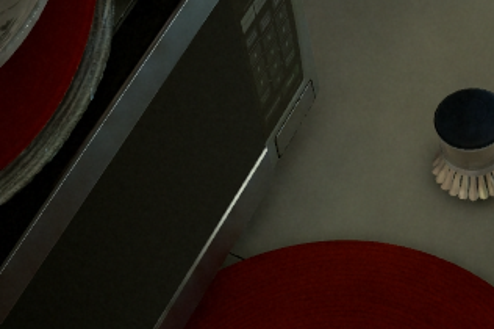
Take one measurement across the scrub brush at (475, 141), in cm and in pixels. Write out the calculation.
Real size ≈ 9.1 cm
Opposite edges: (473, 200), (477, 87)
Size in pixels = √((477 − 473)² + (200 − 87)²) = 113 px
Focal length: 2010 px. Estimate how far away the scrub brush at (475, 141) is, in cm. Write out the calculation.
Distance from the camera = focal length × real size ÷ size in pixels = 2010 × 9.1 ÷ 113 = 161.9 cm
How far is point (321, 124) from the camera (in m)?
1.661
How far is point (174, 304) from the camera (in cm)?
148.4
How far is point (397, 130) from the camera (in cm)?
165.2
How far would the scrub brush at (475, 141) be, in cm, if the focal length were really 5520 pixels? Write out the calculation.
Distance from the camera = focal length × real size ÷ size in pixels = 5520 × 9.1 ÷ 113 = 444.5 cm
